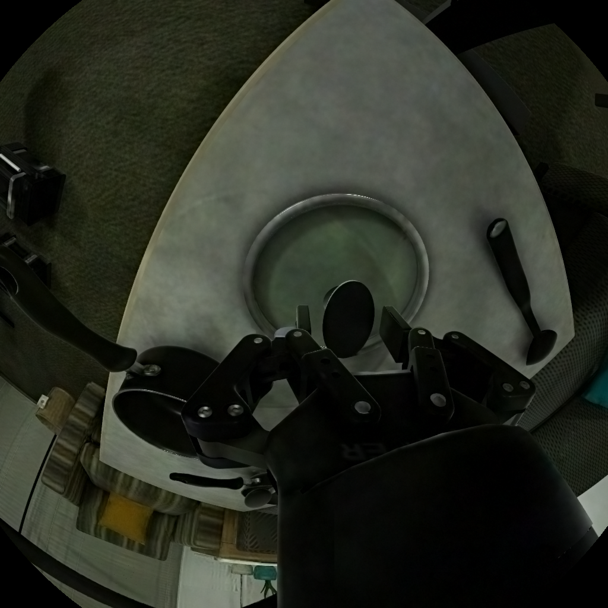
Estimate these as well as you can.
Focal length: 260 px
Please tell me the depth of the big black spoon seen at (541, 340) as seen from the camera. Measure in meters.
0.232m.
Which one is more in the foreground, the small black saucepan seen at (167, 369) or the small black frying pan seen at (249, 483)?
The small black saucepan.
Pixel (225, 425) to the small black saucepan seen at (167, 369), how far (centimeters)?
17.2cm.
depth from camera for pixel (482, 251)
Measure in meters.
0.194m.
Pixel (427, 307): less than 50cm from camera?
Yes.
